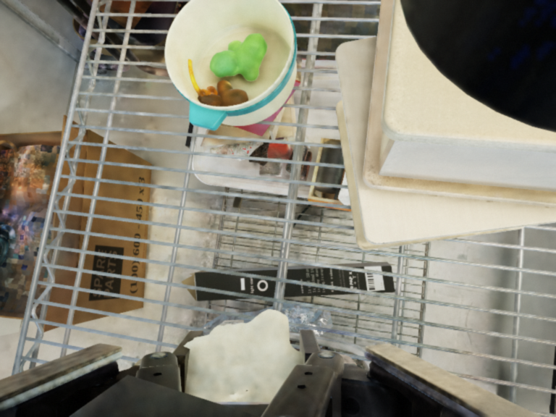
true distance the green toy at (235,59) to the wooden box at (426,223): 25.0 centimeters
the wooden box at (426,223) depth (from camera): 25.2 centimeters
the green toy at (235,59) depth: 38.1 centimeters
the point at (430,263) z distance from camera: 102.8 centimeters
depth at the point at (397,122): 15.2 centimeters
